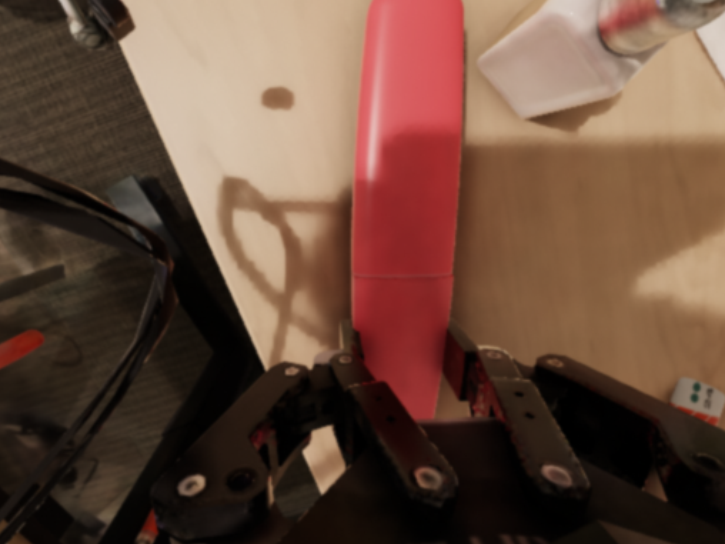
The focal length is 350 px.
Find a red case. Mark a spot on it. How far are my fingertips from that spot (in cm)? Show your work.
Where the fingertips would meet: pixel (395, 337), depth ~ 17.0 cm
Red case: pixel (416, 172), depth ~ 12.8 cm
Forward = object depth - fingertip depth = 12.8 - 17.0 = -4.2 cm
Right of the fingertips ~ 0.2 cm
Down from the fingertips ~ -6.5 cm
Total distance = sqrt(forward**2 + right**2 + down**2) = sqrt((-4.2)**2 + 0.2**2 + (-6.5)**2) = 7.7 cm
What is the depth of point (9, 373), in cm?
103.4
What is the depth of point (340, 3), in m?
0.131
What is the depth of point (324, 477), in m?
0.208
